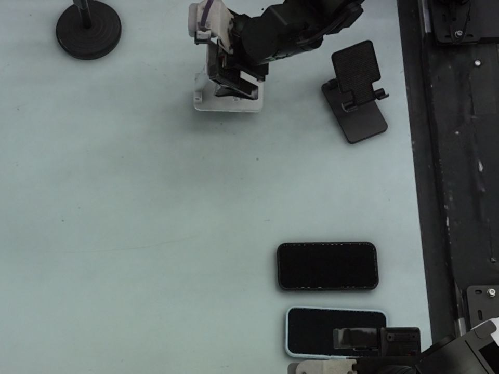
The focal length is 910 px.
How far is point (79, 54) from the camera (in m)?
1.545
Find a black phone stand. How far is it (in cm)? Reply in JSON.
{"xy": [360, 64], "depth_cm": 140.2}
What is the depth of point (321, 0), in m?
1.192
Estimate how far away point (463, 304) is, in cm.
137.2
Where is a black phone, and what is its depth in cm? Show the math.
Location: (322, 262)
Opposite edges: (277, 267), (377, 265)
Size in pixels = √((377 − 277)² + (267 − 265)²) = 100 px
Actual size ≈ 15.2 cm
Distance = focal length × actual size / size in pixels = 910 × 15.2 / 100 = 138.3 cm
